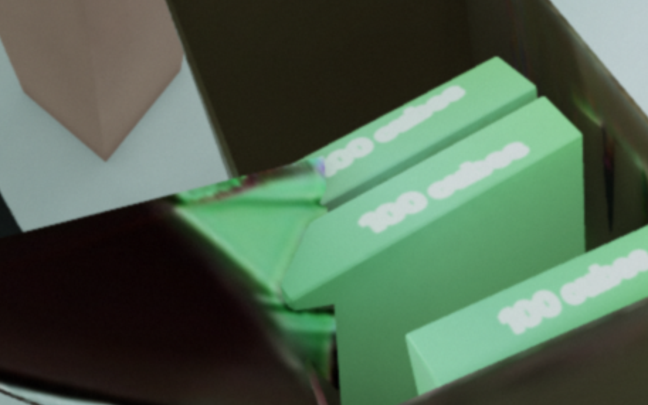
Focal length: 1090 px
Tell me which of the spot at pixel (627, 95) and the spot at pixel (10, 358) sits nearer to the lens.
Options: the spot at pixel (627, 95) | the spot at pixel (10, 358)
the spot at pixel (10, 358)
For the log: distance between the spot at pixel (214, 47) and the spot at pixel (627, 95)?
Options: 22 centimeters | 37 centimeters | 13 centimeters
37 centimeters
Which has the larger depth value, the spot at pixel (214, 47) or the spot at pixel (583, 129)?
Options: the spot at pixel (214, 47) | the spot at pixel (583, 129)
the spot at pixel (214, 47)
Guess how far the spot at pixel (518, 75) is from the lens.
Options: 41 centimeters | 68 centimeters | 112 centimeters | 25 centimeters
68 centimeters
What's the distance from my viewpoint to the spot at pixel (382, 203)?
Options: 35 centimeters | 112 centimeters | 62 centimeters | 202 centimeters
62 centimeters
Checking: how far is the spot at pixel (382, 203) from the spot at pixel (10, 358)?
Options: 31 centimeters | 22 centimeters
22 centimeters
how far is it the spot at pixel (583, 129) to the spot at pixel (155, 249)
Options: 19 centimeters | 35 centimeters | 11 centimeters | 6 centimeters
35 centimeters
